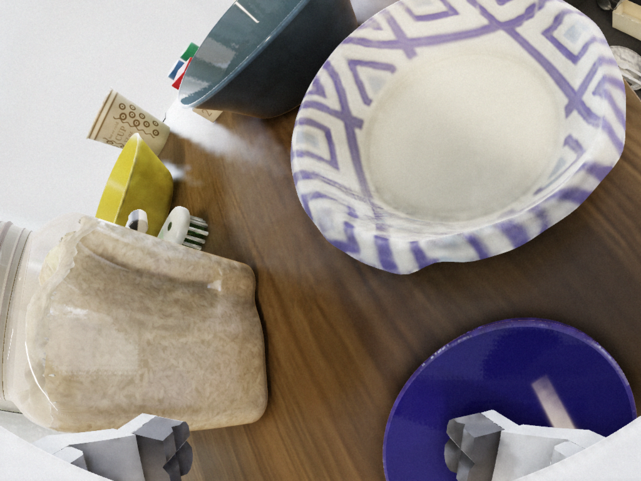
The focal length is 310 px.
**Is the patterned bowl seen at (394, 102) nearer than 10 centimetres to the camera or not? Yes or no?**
No

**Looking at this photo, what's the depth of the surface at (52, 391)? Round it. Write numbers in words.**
Seven centimetres

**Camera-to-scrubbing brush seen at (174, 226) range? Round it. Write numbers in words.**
Twenty-three centimetres

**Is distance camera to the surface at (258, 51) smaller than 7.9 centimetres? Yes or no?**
No

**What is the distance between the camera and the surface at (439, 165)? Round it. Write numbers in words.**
Thirteen centimetres

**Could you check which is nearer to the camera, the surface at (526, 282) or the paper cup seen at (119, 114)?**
The surface at (526, 282)

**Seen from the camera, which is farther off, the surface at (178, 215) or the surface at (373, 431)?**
The surface at (178, 215)

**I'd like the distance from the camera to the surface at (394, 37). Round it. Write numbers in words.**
Fourteen centimetres

